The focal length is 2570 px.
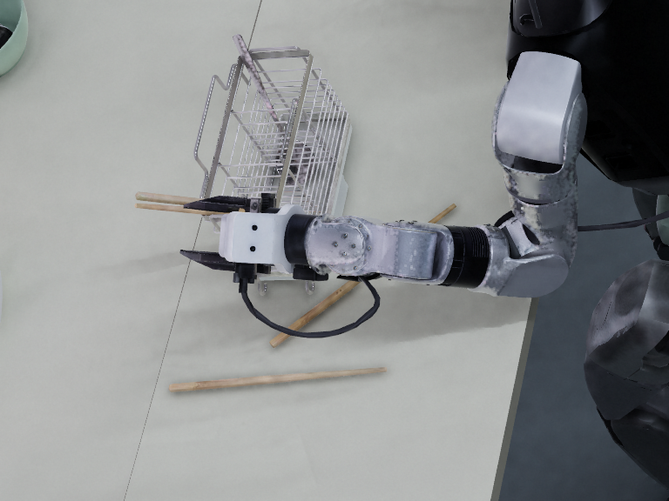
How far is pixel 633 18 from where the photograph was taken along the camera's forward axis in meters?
2.35

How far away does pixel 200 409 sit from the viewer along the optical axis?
264.8cm

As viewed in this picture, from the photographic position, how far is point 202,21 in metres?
2.93

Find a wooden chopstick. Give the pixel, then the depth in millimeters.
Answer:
(183, 386), 2660 millimeters

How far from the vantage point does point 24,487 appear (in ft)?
8.79

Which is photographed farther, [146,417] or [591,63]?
[146,417]

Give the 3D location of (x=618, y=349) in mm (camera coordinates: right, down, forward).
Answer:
(296, 103, 2681)

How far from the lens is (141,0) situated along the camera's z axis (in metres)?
2.98

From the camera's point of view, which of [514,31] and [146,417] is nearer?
[514,31]

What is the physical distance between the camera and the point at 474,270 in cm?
243.9

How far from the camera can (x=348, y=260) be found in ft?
7.96

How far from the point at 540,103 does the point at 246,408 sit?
510mm

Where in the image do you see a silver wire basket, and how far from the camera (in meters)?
(329, 167), 2.722 meters

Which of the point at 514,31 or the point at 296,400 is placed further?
the point at 296,400

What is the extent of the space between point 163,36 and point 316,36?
19.5cm

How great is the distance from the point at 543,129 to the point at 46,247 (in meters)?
0.74

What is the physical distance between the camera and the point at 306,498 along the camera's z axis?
254.5 centimetres

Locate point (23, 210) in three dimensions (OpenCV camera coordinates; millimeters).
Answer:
(-347, -44, 2877)

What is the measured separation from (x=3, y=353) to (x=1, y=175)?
9.46 inches
